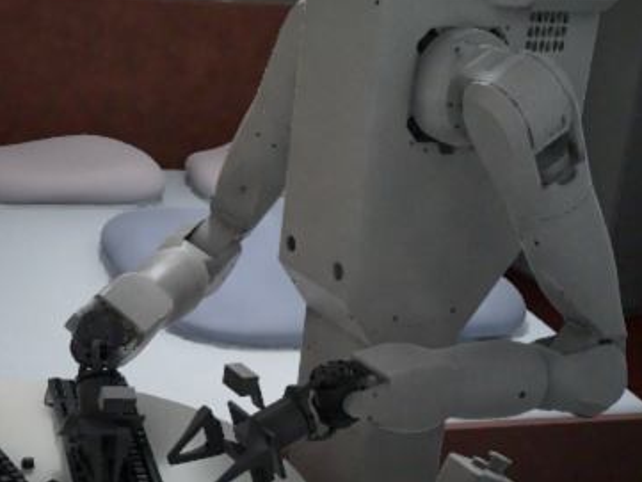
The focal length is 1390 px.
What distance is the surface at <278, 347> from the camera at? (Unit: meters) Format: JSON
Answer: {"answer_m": 3.24}
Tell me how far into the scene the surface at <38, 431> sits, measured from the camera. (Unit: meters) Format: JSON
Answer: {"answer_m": 2.03}
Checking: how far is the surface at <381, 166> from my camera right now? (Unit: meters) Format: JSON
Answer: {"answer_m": 1.84}
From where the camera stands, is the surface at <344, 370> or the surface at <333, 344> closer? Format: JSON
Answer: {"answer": "surface at <344, 370>"}
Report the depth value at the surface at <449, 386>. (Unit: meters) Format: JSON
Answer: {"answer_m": 1.76}
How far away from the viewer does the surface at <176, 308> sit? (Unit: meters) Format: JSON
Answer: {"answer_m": 2.03}
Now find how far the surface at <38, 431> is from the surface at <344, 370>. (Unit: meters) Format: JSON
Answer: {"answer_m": 0.58}
